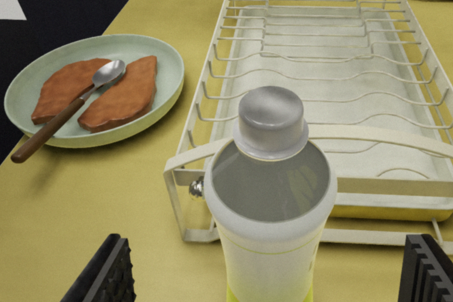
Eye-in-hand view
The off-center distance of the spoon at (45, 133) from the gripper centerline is 21 cm to the left.
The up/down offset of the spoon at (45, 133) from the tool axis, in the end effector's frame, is 5 cm down.
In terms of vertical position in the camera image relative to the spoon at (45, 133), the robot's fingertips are further down.
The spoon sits 36 cm from the camera.
